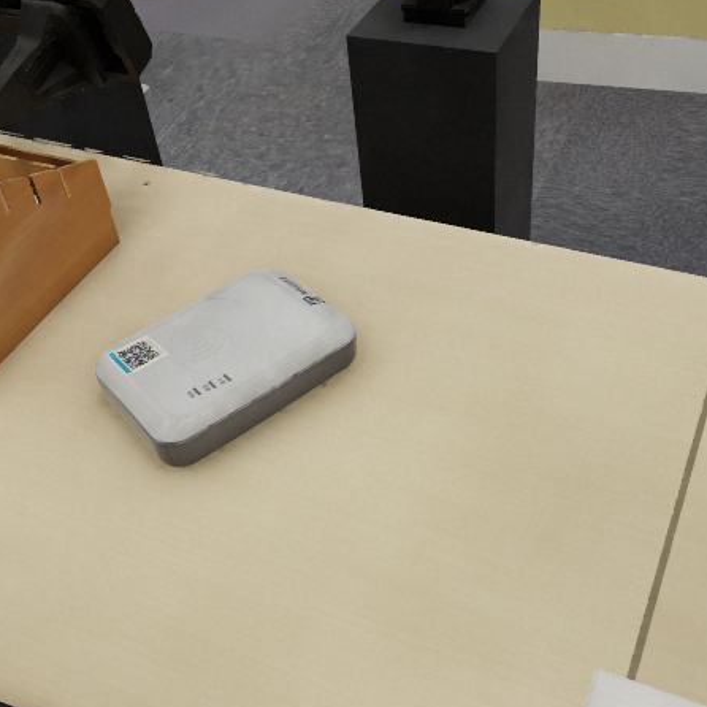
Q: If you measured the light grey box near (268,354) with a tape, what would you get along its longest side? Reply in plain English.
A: 126 mm end to end.
